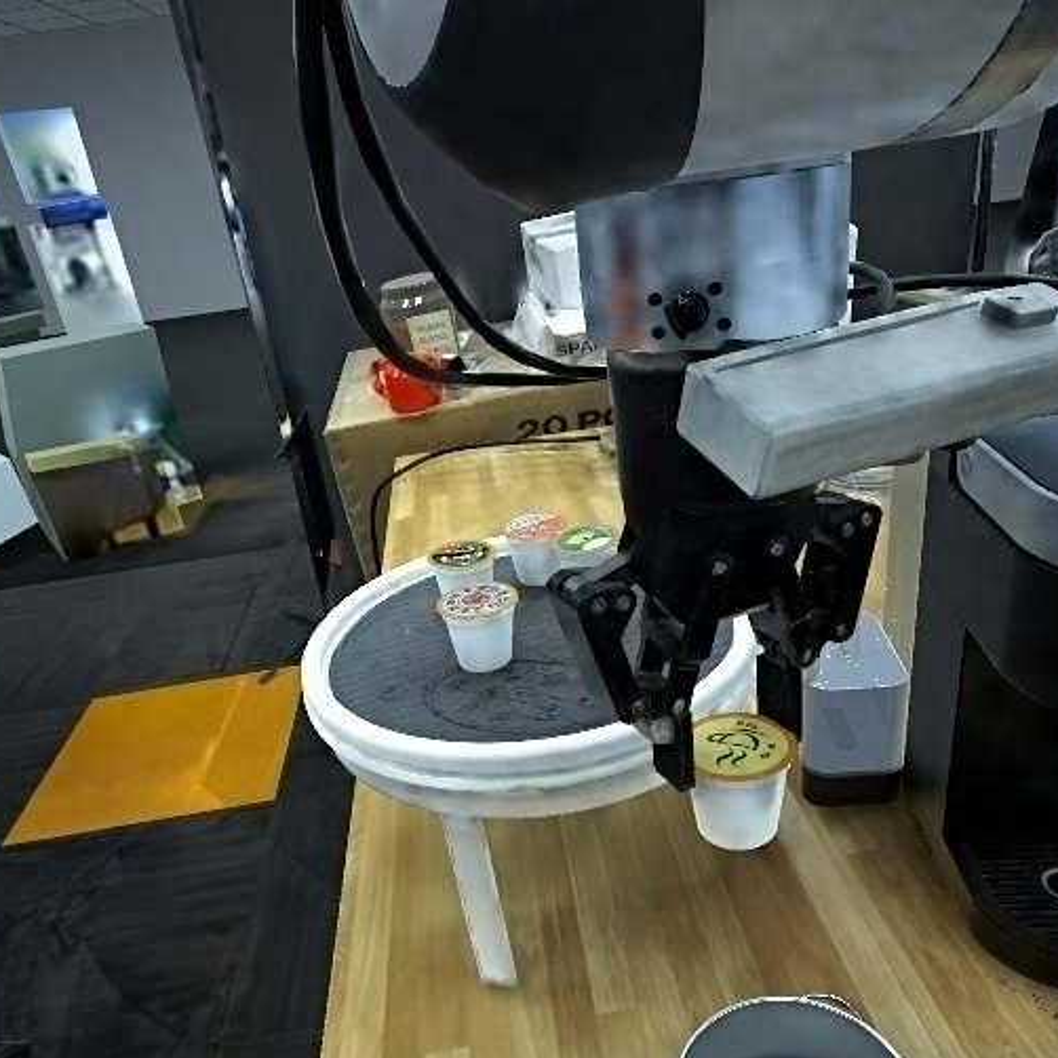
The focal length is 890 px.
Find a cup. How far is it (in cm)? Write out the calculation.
Pixel: (745, 763)
Endpoints: (742, 849), (746, 712)
Apparent size = sqrt((746 - 742)**2 + (849 - 712)**2) = 137 px
Real size ~ 5.9 cm
Depth = focal length * real size / apparent size = 890 * 5.9 / 137 = 38.3 cm
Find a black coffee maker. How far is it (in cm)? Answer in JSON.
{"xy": [1033, 879], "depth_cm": 57.2}
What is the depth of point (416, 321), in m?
1.904
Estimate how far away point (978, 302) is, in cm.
25.9
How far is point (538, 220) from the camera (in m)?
2.086
